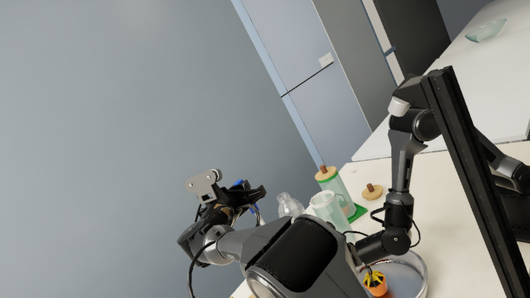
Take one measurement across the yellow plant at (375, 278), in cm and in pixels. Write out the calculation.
Physical size ~ 5.5 cm
Edge pixels: (366, 288), (381, 272)
Size in the image = sqrt((381 - 366)**2 + (288 - 272)**2) = 22 px
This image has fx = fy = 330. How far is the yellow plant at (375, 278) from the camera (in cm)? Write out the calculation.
Distance = focal length * physical size / size in the image = 330 * 5.5 / 22 = 82.5 cm
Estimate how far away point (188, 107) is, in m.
1.54
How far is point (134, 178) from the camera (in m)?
1.39
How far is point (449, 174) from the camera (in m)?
1.14
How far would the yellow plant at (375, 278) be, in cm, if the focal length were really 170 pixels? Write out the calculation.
Distance = focal length * physical size / size in the image = 170 * 5.5 / 22 = 42.5 cm
